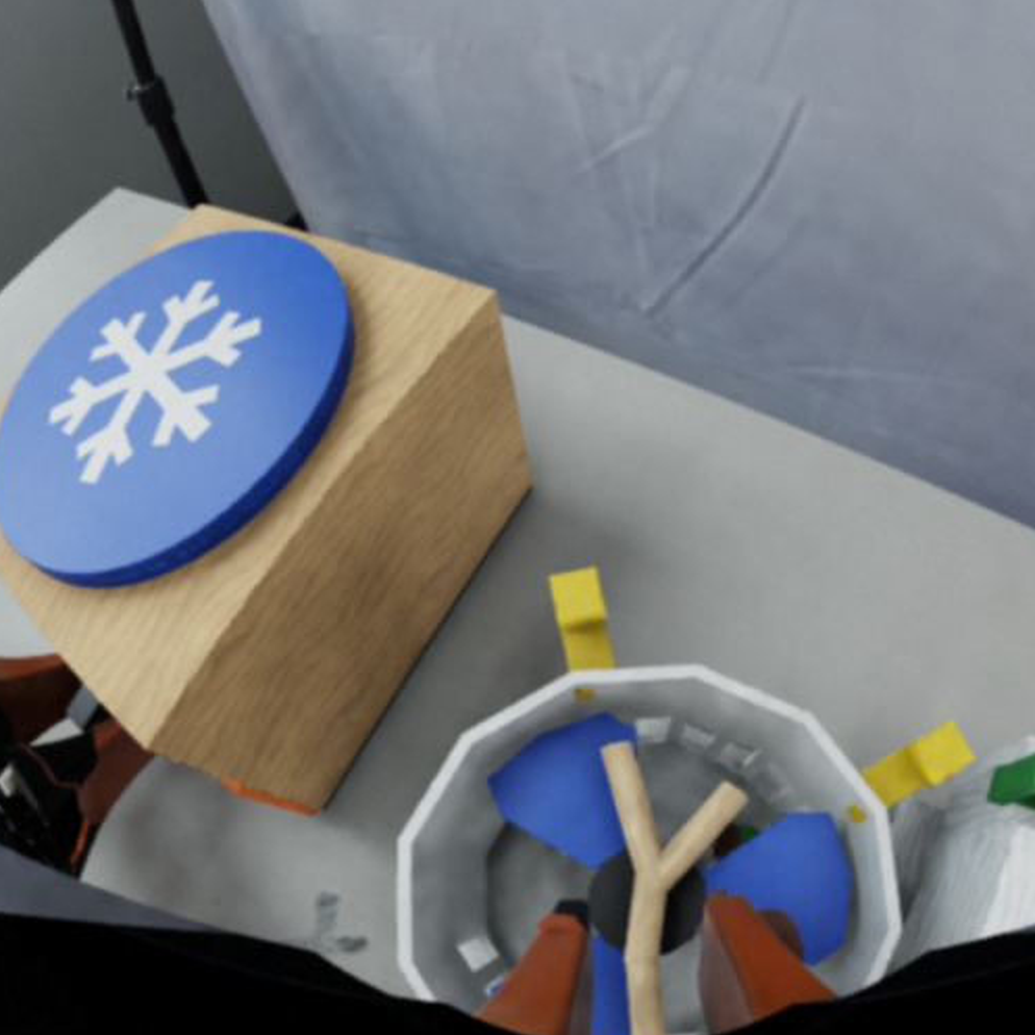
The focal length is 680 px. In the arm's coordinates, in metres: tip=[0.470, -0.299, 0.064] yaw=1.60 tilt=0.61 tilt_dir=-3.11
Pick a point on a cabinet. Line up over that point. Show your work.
Cabinet: pixel (421, 482)
Where the gripper would land: (645, 922)
Error right in the picture ≈ -0.072 m
Error up in the picture ≈ 0.132 m
Picture right, in the arm's axes = (cos(yaw), sin(yaw)) = (cos(1.60), sin(1.60)) = (-0.029, 1.000)
Picture up, in the arm's axes = (-sin(yaw), cos(yaw)) = (-1.000, -0.029)
Move = error right × picture right + error up × picture up = -0.072 × (-0.029, 1.000) + 0.132 × (-1.000, -0.029) = (-0.130, -0.076) m
Goal = tip + move = (0.470, -0.299) + (-0.130, -0.076) = (0.340, -0.375) m
Distance to move = √((-0.130)² + (-0.076)²) = 0.151 m
Lined up before moving (within 0.02 m)? 0.151 ≥ 0.02, so no
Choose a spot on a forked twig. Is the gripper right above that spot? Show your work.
Forked twig: pixel (644, 1002)
Where the gripper would land: (645, 922)
Error right in the picture ≈ -0.001 m
Error up in the picture ≈ -0.021 m
Picture right, in the arm's axes = (cos(yaw), sin(yaw)) = (cos(1.60), sin(1.60)) = (-0.029, 1.000)
Picture up, in the arm's axes = (-sin(yaw), cos(yaw)) = (-1.000, -0.029)
Move = error right × picture right + error up × picture up = -0.001 × (-0.029, 1.000) + (-0.021) × (-1.000, -0.029) = (0.021, 0.000) m
Goal = tip + move = (0.470, -0.299) + (0.021, 0.000) = (0.491, -0.299) m
Distance to move = √(0.021² + 0.000²) = 0.021 m
Lined up (within 0.02 m)? 0.021 ≥ 0.02, so no
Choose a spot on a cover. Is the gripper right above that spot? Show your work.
Cover: pixel (171, 434)
Where the gripper would land: (645, 922)
Error right in the picture ≈ -0.140 m
Error up in the picture ≈ 0.118 m
Picture right, in the arm's axes = (cos(yaw), sin(yaw)) = (cos(1.60), sin(1.60)) = (-0.029, 1.000)
Picture up, in the arm's axes = (-sin(yaw), cos(yaw)) = (-1.000, -0.029)
Move = error right × picture right + error up × picture up = -0.140 × (-0.029, 1.000) + 0.118 × (-1.000, -0.029) = (-0.114, -0.143) m
Goal = tip + move = (0.470, -0.299) + (-0.114, -0.143) = (0.356, -0.442) m
Distance to move = √((-0.114)² + (-0.143)²) = 0.183 m
Lined up (within 0.02 m)? 0.183 ≥ 0.02, so no
